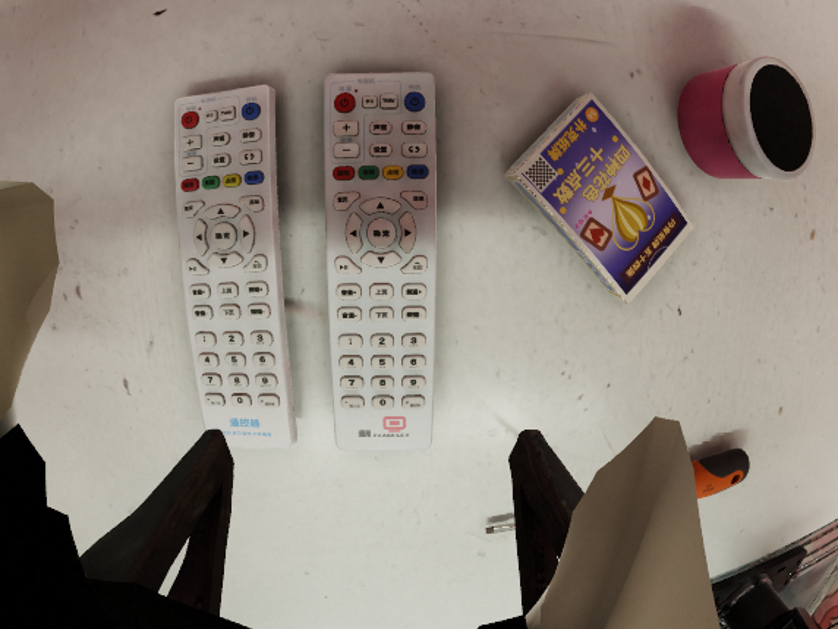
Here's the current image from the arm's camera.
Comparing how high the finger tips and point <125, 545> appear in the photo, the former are higher.
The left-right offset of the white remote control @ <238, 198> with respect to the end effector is 0.063 m left.
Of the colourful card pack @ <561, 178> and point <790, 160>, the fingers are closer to the colourful card pack @ <561, 178>.
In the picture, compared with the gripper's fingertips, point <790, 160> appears higher.
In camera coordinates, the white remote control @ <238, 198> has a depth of 0.190 m.
